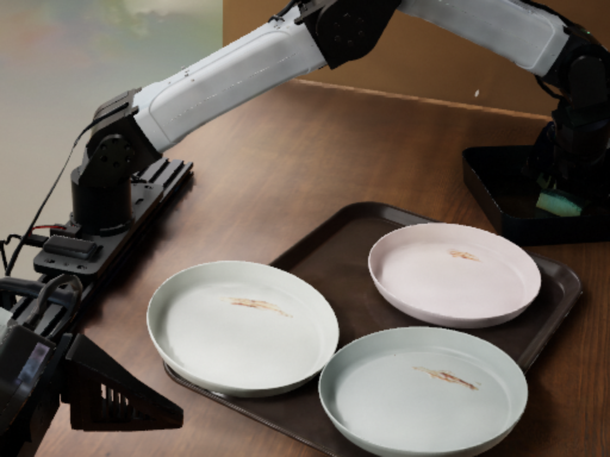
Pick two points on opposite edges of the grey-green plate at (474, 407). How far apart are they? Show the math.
True size ≈ 18.6 cm
Edges: (319, 392), (527, 392)
Size in pixels = 527 - 319 = 208 px
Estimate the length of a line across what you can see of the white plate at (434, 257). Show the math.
True size ≈ 18.2 cm
Edges: (371, 276), (540, 276)
Size in pixels = 540 - 371 = 169 px
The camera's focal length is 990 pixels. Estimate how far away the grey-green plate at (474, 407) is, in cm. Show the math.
Depth = focal length × true size / size in pixels = 990 × 18.6 / 208 = 88.5 cm
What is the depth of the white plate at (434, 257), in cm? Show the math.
Depth = focal length × true size / size in pixels = 990 × 18.2 / 169 = 106.6 cm
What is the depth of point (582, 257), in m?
1.149
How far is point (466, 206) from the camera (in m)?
1.239
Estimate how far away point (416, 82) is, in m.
1.509
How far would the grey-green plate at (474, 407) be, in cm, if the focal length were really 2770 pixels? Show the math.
Depth = focal length × true size / size in pixels = 2770 × 18.6 / 208 = 247.7 cm
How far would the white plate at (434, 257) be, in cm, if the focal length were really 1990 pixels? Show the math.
Depth = focal length × true size / size in pixels = 1990 × 18.2 / 169 = 214.3 cm
